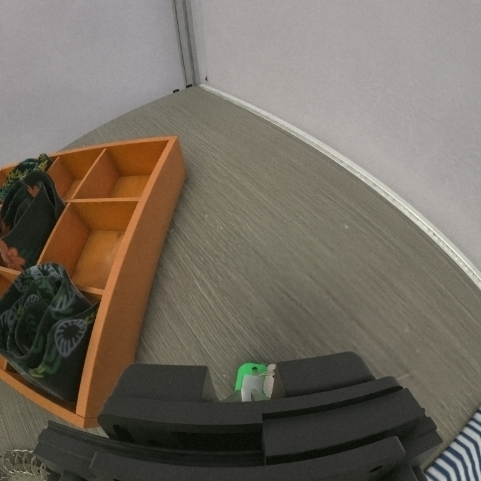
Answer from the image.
Q: For alignment with point (228, 369), would you move the gripper left or right? Tell me briefly.
A: Point (228, 369) is positioned to the gripper's left.
Q: How far must the arm move sideways so the gripper is aligned with point (79, 237)? Tell me briefly.
A: Lining my fingers up with point (79, 237) takes a sideways move of 16.0cm left.
Q: Is point (86, 143) left or right of the gripper, and by how much? Tell me briefly.
A: Taken left-right from the claw, point (86, 143) is located 26.7cm left.
